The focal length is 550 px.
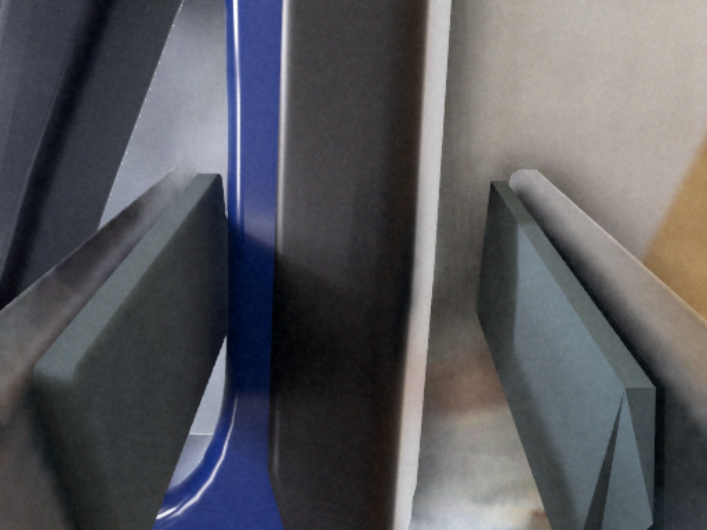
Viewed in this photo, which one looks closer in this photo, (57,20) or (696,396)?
(696,396)

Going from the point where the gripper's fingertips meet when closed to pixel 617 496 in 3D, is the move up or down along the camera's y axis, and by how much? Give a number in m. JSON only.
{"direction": "down", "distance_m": 0.019}

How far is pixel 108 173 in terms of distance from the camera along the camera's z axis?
8.6 cm

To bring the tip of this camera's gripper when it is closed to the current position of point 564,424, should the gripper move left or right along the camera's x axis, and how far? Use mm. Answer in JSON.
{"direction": "right", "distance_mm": 18}

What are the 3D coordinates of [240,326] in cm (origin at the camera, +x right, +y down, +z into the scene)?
(-1.3, 0.7, 6.4)

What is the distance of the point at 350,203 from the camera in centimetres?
5.8

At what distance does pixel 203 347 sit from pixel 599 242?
1.78 inches

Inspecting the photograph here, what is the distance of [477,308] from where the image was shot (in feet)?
0.27

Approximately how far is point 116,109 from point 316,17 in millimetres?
40

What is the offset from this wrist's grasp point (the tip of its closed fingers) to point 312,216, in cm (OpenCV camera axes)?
(-0.5, -0.2, -2.0)

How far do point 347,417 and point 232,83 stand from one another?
3.9cm

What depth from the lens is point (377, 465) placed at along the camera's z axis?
0.06 meters

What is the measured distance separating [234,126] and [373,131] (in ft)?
0.05

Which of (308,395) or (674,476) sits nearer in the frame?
(674,476)

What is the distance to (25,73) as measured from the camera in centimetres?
7.2

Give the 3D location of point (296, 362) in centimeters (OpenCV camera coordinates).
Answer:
(-0.6, 1.1, 6.2)

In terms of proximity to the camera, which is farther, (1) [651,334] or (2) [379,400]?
(2) [379,400]

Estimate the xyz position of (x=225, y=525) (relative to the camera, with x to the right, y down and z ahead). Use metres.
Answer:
(-0.016, 0.032, 0.067)

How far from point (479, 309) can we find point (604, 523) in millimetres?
40

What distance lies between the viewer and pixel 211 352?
2.74 inches

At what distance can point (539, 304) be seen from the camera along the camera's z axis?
0.05m

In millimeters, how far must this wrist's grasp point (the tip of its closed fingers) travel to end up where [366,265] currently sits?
21

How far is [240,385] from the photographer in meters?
0.07

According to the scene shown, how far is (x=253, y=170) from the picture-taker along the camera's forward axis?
61 mm

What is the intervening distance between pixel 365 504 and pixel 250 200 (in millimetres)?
36
